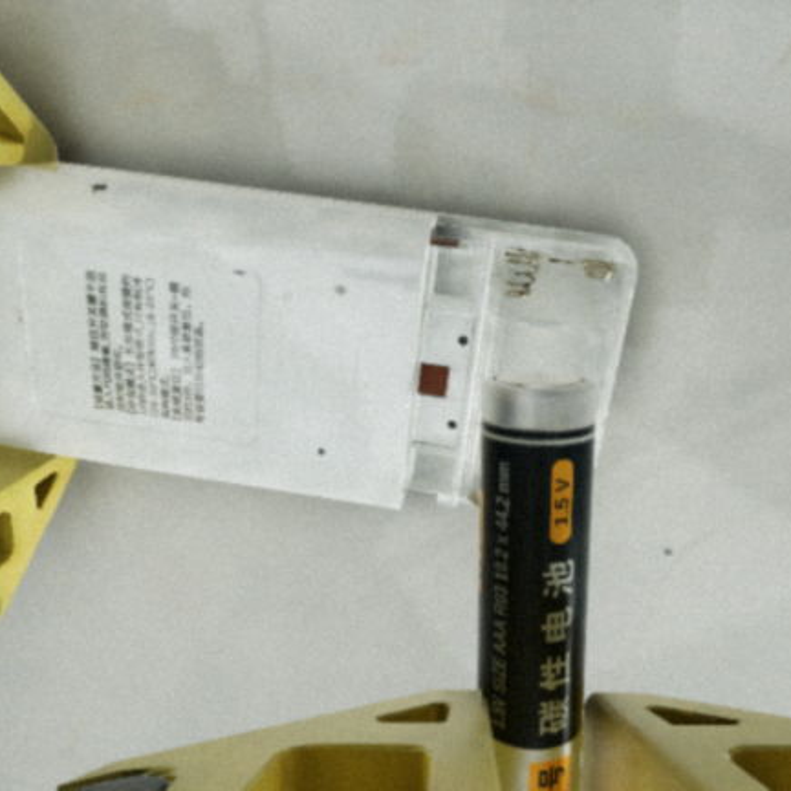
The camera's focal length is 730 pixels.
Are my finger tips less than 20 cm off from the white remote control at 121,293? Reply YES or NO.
YES
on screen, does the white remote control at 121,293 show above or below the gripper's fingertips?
above
